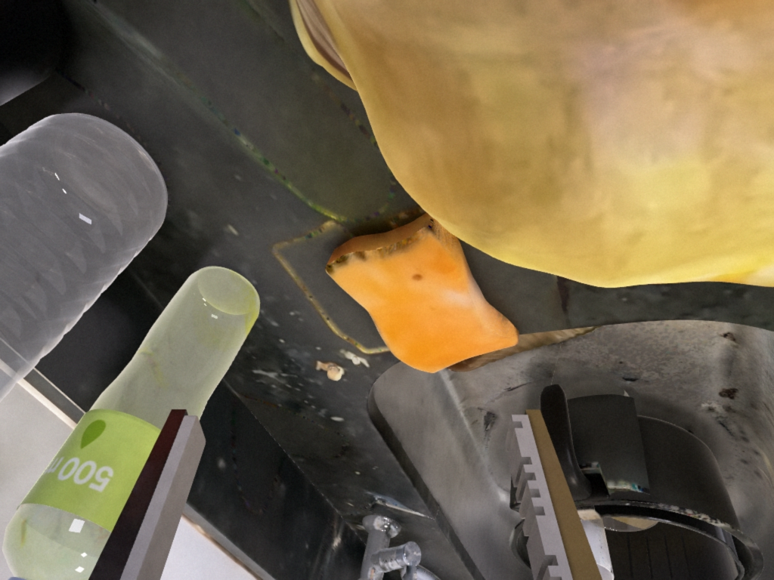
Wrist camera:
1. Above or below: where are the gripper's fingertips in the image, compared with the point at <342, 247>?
below
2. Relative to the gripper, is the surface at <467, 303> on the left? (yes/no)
no
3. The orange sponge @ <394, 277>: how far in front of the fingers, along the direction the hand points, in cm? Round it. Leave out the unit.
17
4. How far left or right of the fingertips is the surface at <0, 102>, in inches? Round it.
left by 7
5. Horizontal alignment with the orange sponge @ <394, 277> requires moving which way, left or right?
right
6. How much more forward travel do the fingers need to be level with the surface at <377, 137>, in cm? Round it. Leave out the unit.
6
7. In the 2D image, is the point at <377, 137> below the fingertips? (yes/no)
no
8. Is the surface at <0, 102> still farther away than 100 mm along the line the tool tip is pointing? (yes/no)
yes
